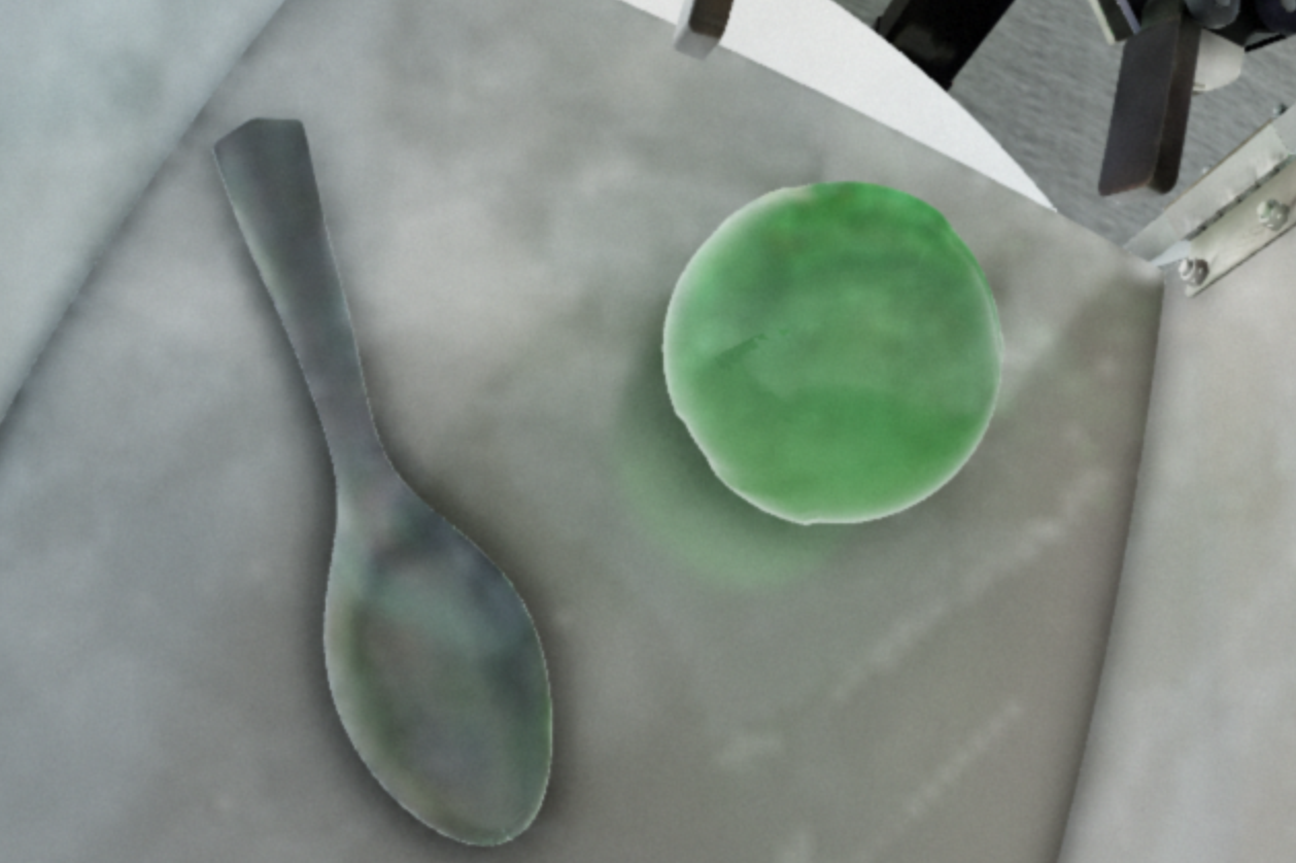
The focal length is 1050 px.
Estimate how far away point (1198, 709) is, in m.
0.184
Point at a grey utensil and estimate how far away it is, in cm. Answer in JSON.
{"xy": [423, 660], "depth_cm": 17.9}
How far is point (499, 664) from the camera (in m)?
0.181
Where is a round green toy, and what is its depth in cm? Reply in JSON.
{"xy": [897, 357], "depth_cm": 17.0}
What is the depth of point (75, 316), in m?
0.183
